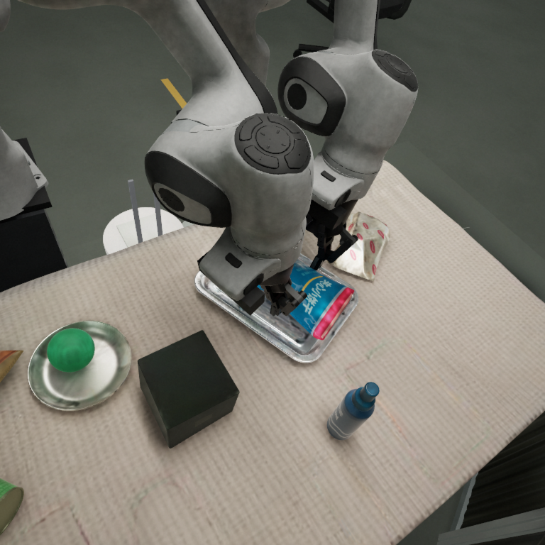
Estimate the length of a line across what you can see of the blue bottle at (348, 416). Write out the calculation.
Physical span ~ 3.9 cm
Edge pixels: (337, 406), (360, 426)
Span in the image = sqrt((360 - 337)**2 + (426 - 406)**2) = 30 px
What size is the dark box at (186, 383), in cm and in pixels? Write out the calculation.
Physical span ~ 12.7 cm
Edge pixels: (168, 345), (207, 426)
Span in the image = sqrt((207 - 168)**2 + (426 - 345)**2) = 90 px
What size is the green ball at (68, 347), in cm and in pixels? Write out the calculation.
Physical span ~ 6.1 cm
Edge pixels: (55, 334), (86, 365)
Span in the image = sqrt((86 - 55)**2 + (365 - 334)**2) = 44 px
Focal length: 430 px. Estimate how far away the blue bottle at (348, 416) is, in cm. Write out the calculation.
Depth = focal length * physical span / span in the image = 430 * 3.9 / 30 = 55.9 cm
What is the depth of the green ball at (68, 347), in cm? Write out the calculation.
Depth = focal length * physical span / span in the image = 430 * 6.1 / 44 = 59.6 cm
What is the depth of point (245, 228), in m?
0.45
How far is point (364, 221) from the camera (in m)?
0.85
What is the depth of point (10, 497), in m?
0.49
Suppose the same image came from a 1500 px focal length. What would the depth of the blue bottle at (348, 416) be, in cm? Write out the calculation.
Depth = focal length * physical span / span in the image = 1500 * 3.9 / 30 = 195.0 cm
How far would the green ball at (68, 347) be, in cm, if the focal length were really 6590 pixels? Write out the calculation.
Depth = focal length * physical span / span in the image = 6590 * 6.1 / 44 = 913.6 cm
